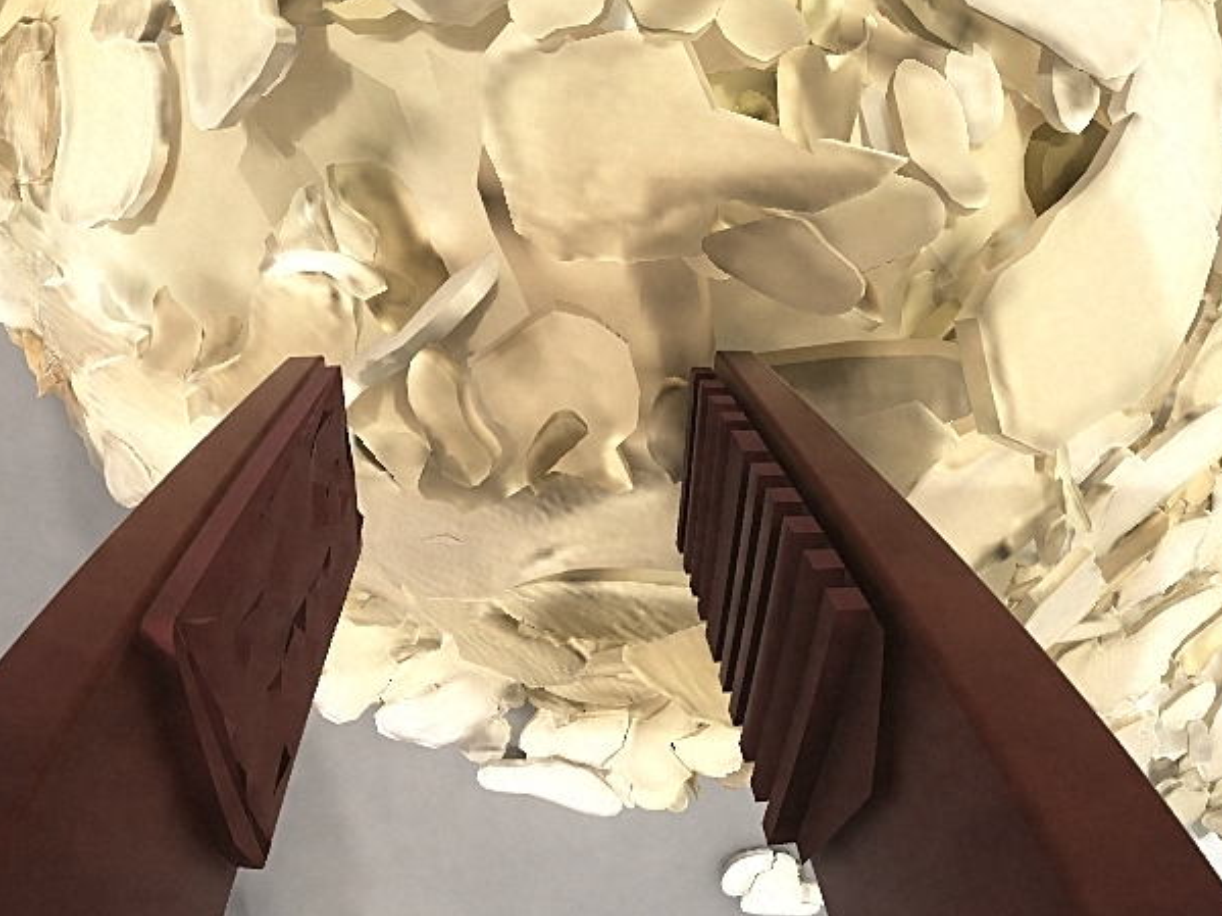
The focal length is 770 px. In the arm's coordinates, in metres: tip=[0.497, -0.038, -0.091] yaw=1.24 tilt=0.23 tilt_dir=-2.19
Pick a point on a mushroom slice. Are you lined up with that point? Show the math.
Mushroom slice: pixel (529, 372)
Where the gripper would land: (537, 429)
Gap right in the picture ≈ 0.000 m
Gap up in the picture ≈ 0.007 m
Picture right, in the arm's axes = (cos(yaw), sin(yaw)) = (cos(1.24), sin(1.24)) = (0.325, 0.946)
Picture up, in the arm's axes = (-sin(yaw), cos(yaw)) = (-0.946, 0.325)
Move = gap right × picture right + gap up × picture up = 0.000 × (0.325, 0.946) + 0.007 × (-0.946, 0.325) = (-0.007, 0.002) m
Goal = tip + move = (0.497, -0.038) + (-0.007, 0.002) = (0.490, -0.036) m
Distance to move = √((-0.007)² + 0.002²) = 0.007 m
Lined up (within 0.02 m)? 0.007 < 0.02, so yes
